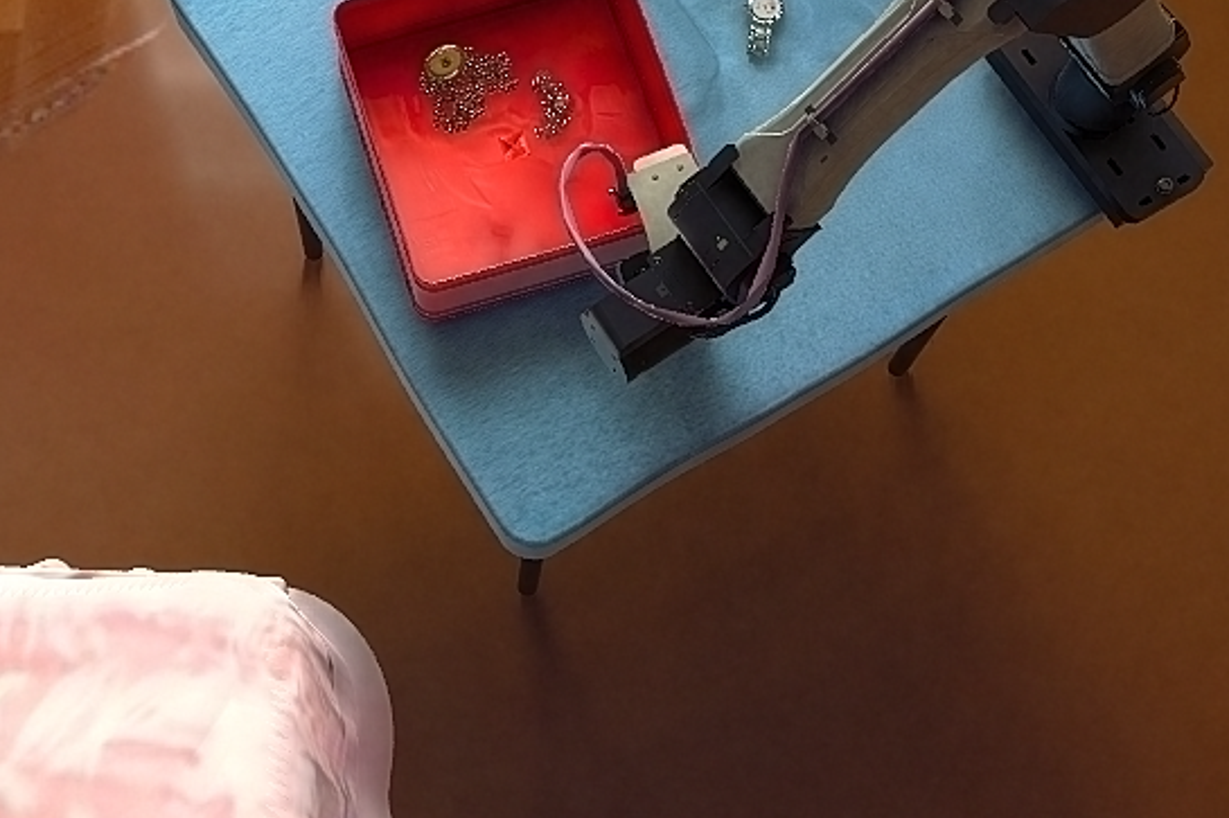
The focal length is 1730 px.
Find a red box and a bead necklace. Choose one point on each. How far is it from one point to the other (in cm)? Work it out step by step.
Red box: at (492, 194), depth ≈ 138.1 cm
Bead necklace: at (449, 57), depth ≈ 139.7 cm
Difference in the image plane ≈ 12.0 cm
Depth difference = 139.7 − 138.1 = 1.6 cm
Total distance = √(difference in the image plane² + depth difference²) = √(12.0² + 1.6²) = 12.1 cm
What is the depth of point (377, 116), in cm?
140.1
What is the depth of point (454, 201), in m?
1.38
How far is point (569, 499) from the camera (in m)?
1.32
